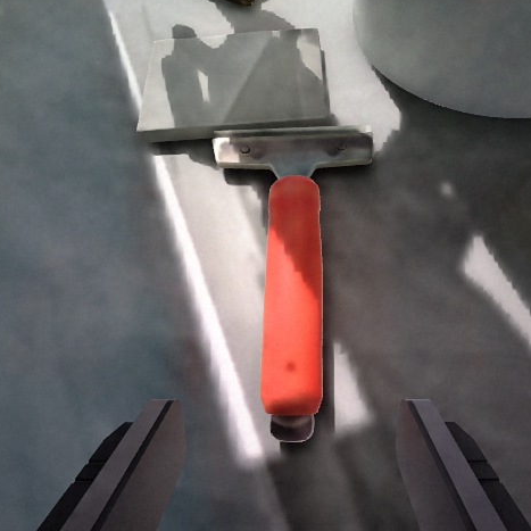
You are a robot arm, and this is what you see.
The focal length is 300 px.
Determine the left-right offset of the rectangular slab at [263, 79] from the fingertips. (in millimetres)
left: 24
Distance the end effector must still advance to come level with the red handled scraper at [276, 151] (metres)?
0.134
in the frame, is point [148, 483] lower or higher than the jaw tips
Lower
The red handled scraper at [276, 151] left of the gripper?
Yes
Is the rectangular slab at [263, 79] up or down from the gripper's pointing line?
up
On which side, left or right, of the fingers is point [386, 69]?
right
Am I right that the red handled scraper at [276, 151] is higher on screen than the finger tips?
Yes
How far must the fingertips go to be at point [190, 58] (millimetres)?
252
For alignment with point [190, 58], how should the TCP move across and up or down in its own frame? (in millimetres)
left: 79, up: 148
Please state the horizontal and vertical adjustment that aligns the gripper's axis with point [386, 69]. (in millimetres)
right: 64, up: 137
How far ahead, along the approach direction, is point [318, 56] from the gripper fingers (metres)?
0.181
